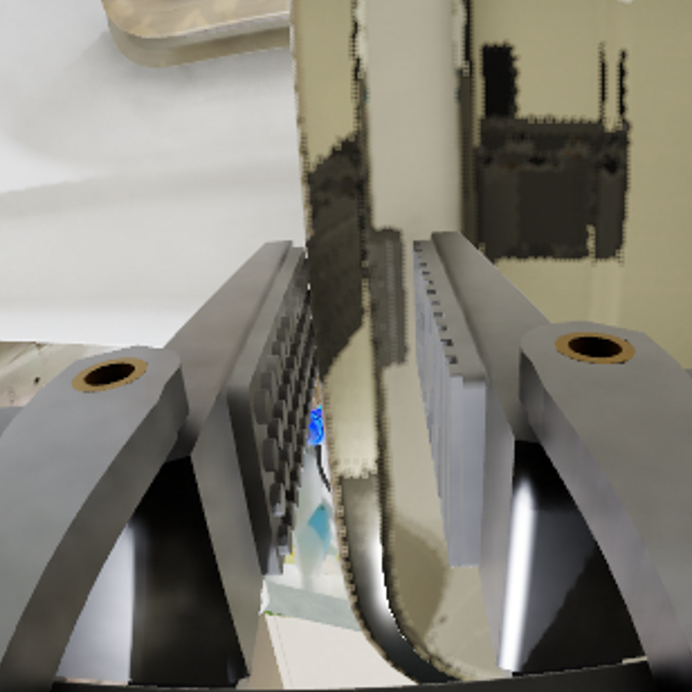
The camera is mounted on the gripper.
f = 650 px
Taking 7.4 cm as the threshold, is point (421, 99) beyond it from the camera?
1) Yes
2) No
1
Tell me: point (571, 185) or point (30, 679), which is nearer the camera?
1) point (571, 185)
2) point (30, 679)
2
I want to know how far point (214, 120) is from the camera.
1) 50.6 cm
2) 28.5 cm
2
